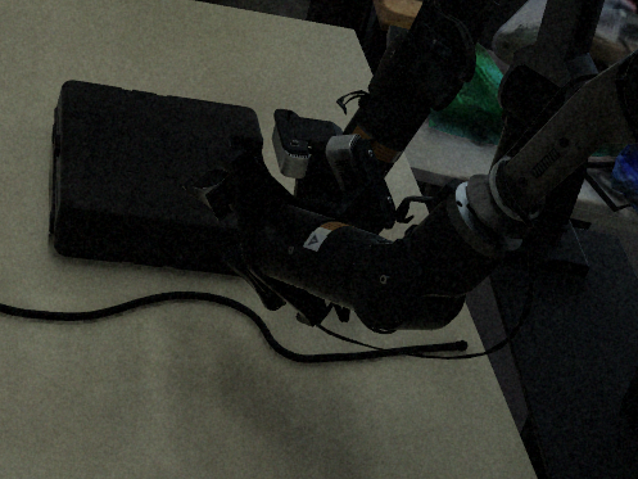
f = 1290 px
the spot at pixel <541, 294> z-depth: 1.323 m
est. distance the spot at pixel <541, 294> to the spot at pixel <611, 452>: 0.247 m
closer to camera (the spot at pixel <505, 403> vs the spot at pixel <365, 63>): the spot at pixel <505, 403>
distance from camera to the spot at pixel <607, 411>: 1.167 m
